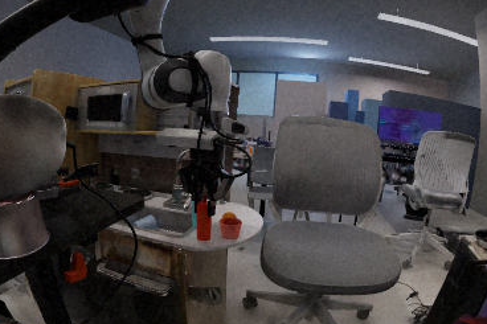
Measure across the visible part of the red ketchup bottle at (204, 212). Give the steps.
Real size ≈ 10.2 cm
Opposite edges: (204, 195), (204, 240)
Size in the image = 240 − 195 = 45 px
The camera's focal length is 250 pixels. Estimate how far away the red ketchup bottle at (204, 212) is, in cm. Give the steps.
Distance = focal length × real size / size in the image = 250 × 10.2 / 45 = 56.7 cm
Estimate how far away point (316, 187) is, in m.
1.023
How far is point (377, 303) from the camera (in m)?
1.112
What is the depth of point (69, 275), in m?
0.367
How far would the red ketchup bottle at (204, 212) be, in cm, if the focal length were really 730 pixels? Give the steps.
Distance = focal length × real size / size in the image = 730 × 10.2 / 45 = 165.5 cm
